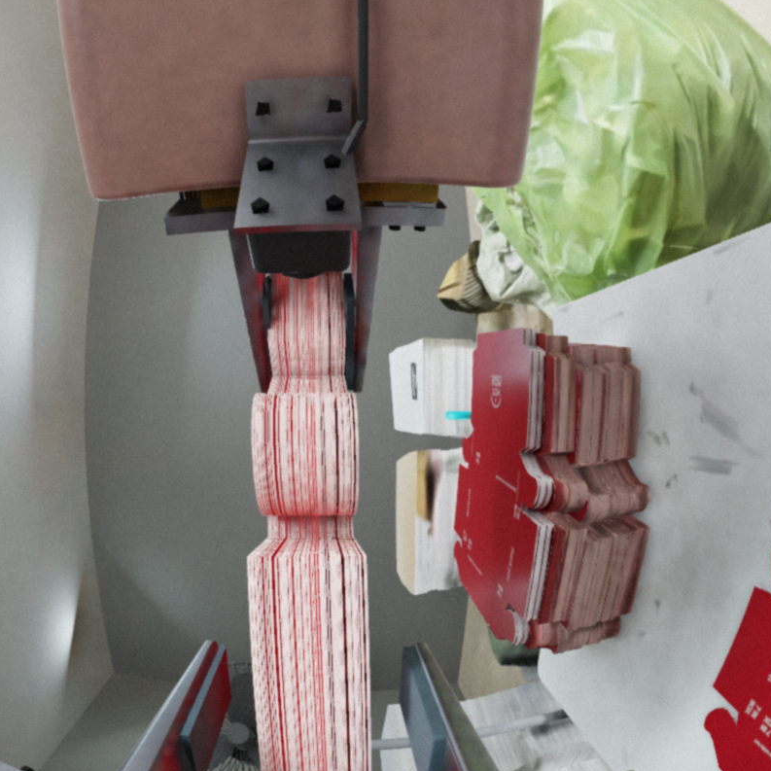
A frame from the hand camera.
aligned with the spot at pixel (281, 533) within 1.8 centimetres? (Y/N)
N
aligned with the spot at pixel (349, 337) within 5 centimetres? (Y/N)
N
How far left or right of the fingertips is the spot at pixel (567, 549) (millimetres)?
248 millimetres to the right, roughly.
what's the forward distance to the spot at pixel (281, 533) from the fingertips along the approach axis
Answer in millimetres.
Roughly 32 millimetres ahead of the tips.
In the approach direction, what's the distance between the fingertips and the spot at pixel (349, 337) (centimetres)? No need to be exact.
4 centimetres.
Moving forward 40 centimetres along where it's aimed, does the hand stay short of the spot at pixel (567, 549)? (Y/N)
N
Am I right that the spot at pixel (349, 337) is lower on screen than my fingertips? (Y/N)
N.
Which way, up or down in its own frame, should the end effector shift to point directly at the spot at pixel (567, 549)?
To aim directly at the spot at pixel (567, 549), the end effector must shift, in its own frame, down.
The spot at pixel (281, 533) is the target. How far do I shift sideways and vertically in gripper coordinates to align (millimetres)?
The gripper should go 12 millimetres to the left and 38 millimetres up.
